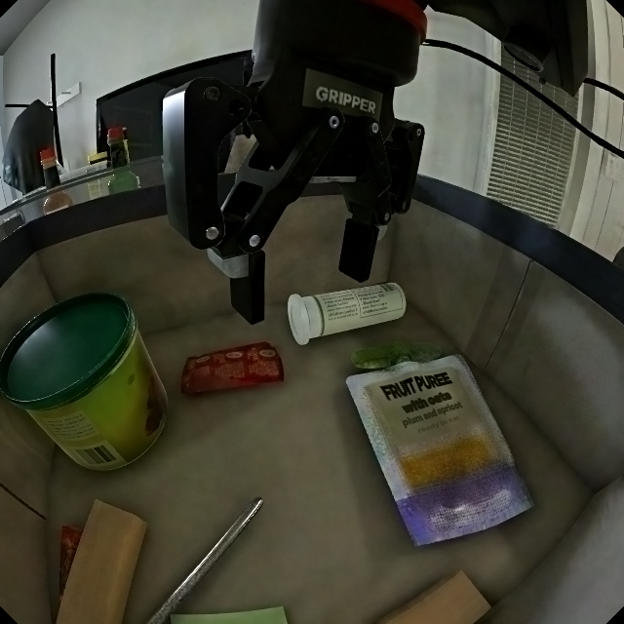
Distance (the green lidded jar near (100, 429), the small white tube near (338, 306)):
16.5 cm.
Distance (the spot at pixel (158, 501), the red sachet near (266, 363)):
11.3 cm.
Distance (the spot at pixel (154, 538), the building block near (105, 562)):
2.9 cm.
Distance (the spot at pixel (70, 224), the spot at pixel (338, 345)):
21.7 cm.
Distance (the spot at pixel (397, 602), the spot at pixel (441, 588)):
2.1 cm.
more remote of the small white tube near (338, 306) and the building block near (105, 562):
The small white tube.
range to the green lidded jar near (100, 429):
10.8 cm.
